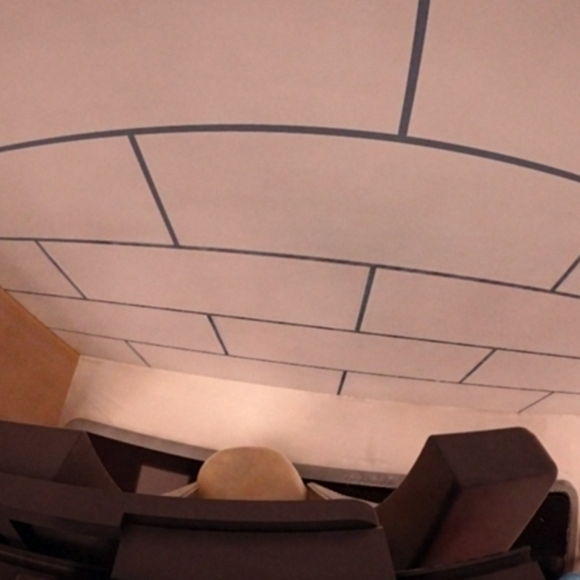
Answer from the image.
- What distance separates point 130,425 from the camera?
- approx. 18.3 centimeters
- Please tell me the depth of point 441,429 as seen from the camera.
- approx. 17.8 centimeters
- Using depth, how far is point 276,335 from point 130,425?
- approx. 10.3 centimeters
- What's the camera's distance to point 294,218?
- approx. 8.5 centimeters
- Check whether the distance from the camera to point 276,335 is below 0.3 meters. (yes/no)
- yes
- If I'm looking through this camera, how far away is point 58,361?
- approx. 18.3 centimeters
